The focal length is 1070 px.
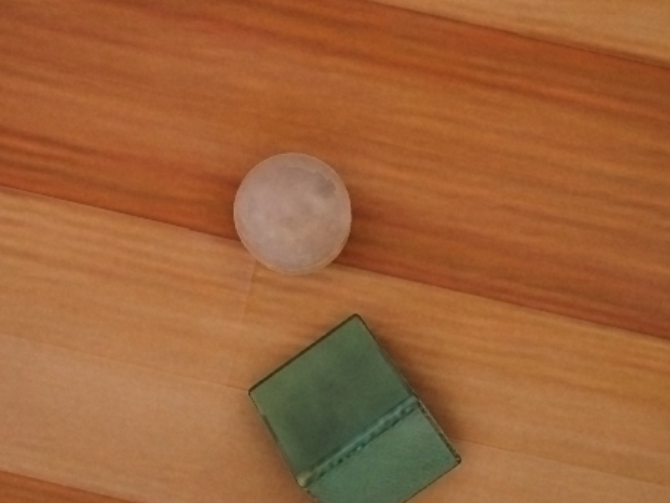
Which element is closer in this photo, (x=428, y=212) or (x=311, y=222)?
(x=311, y=222)

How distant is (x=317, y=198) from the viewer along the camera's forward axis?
17.7 cm

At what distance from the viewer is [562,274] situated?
23.8cm

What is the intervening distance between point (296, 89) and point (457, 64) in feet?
0.119

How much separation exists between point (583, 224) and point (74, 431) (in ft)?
0.398

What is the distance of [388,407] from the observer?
21.8 cm

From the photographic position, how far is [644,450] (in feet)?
0.783

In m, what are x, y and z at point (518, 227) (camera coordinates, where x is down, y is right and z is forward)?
(-0.005, 0.040, 0.238)

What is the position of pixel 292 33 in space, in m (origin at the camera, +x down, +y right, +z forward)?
(-0.049, -0.010, 0.236)

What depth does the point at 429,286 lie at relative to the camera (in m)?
0.237

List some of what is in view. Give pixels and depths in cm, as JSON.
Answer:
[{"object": "green triangular block", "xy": [374, 428], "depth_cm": 21.7}, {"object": "plain wooden toy", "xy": [286, 219], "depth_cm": 17.6}]

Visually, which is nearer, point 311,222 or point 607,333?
point 311,222

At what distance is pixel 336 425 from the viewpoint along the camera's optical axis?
0.221 meters

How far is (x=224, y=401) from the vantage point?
23.6 cm

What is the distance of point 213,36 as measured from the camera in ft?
0.774

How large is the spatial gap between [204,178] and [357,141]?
0.114 feet

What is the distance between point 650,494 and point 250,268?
100 mm
